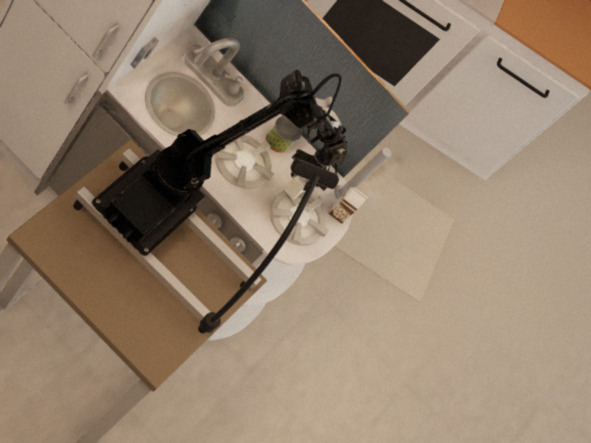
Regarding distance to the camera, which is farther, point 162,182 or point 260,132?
point 260,132

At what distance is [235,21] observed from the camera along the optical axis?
306.7 cm

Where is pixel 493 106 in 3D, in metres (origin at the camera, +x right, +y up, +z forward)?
(0.534, 0.310, 3.769)

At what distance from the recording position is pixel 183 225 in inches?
110.20

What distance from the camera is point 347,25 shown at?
373.4 centimetres

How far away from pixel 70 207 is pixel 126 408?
0.409 meters

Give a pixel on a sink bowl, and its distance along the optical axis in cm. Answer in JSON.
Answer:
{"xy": [173, 111], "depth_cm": 309.4}

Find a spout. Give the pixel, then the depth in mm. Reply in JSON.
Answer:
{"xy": [210, 50], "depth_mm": 2947}

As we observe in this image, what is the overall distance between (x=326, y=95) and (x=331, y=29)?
17.2cm

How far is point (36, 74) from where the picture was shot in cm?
307.7

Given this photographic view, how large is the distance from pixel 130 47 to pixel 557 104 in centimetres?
133.2

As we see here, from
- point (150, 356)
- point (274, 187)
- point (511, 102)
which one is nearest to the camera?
point (150, 356)

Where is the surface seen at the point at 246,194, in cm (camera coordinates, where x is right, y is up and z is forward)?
(-10.6, 5.9, 301.1)

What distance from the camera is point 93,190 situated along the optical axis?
2.744 m

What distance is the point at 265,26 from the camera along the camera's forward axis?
301.9cm

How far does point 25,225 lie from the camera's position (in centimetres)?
264.4

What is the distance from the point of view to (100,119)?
304.0 cm

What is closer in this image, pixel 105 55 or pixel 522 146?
pixel 105 55

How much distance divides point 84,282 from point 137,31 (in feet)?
1.709
